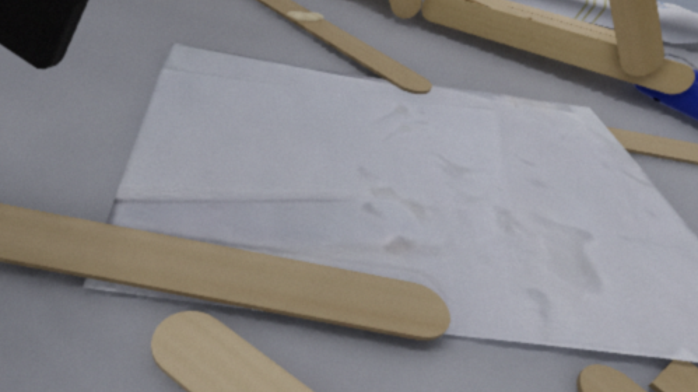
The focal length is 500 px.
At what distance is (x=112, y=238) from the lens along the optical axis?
0.431 feet

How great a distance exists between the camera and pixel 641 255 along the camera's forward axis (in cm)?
19.2

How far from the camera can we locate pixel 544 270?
173 millimetres

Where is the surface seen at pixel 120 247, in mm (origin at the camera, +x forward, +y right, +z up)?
(130, -63, -14)

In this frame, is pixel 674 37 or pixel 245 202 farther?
pixel 674 37

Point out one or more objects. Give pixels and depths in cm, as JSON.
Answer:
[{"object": "wooden popsicle stick structure", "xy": [483, 17], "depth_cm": 31.6}]

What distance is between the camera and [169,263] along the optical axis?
0.130m

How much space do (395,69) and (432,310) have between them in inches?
5.99

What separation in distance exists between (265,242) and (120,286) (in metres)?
0.044

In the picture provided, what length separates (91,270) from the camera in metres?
0.121

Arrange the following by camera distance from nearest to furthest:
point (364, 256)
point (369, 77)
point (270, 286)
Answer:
point (270, 286), point (364, 256), point (369, 77)

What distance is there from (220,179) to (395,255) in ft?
0.207

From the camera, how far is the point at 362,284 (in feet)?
0.471

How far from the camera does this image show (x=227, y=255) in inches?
5.43

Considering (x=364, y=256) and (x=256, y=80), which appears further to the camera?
(x=256, y=80)

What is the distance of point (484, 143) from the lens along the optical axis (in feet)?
0.744

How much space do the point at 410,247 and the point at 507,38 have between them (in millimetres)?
198

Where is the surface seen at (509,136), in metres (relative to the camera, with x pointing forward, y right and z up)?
(0.236, 0.069, 0.025)
